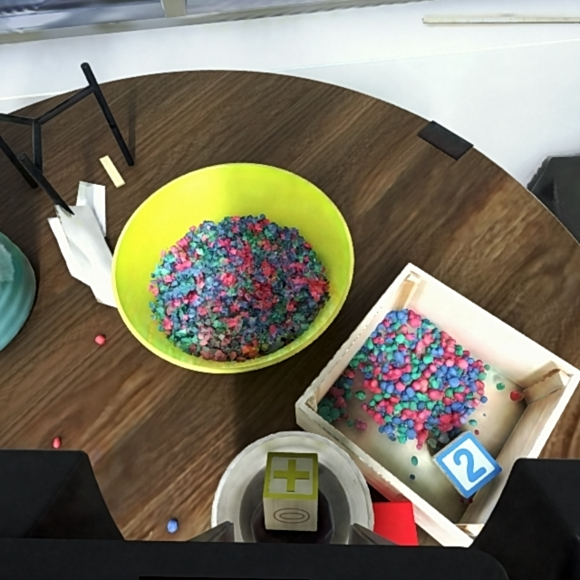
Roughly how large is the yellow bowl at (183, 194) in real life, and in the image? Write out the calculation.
Real size ≈ 17.6 cm
Edge pixels: (111, 268), (353, 268)
Apparent size = 353 − 111 = 242 px
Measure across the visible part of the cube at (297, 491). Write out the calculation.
Real size ≈ 2.9 cm
Edge pixels: (263, 491), (318, 491)
Apparent size = 318 − 263 = 55 px
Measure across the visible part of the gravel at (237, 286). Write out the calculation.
Real size ≈ 13.7 cm
Edge pixels: (162, 331), (309, 243)
Apparent size = √((309 − 162)² + (331 − 243)²) = 171 px
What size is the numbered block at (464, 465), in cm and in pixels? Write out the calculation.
Real size ≈ 3.1 cm
Edge pixels: (447, 479), (484, 449)
Apparent size = √((484 − 447)² + (479 − 449)²) = 48 px
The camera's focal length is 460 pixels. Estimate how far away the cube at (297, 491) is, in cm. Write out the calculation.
Depth = focal length × real size / apparent size = 460 × 2.9 / 55 = 24.3 cm
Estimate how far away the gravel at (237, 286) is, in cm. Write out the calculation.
Depth = focal length × real size / apparent size = 460 × 13.7 / 171 = 36.9 cm
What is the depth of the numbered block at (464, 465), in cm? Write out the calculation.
Depth = focal length × real size / apparent size = 460 × 3.1 / 48 = 29.7 cm
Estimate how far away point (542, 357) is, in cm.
30.0
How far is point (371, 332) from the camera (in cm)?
34.9
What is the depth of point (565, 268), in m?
0.395
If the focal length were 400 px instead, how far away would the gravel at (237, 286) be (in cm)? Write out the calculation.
Depth = focal length × real size / apparent size = 400 × 13.7 / 171 = 32.0 cm
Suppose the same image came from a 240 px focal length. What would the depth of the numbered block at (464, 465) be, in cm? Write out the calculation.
Depth = focal length × real size / apparent size = 240 × 3.1 / 48 = 15.5 cm
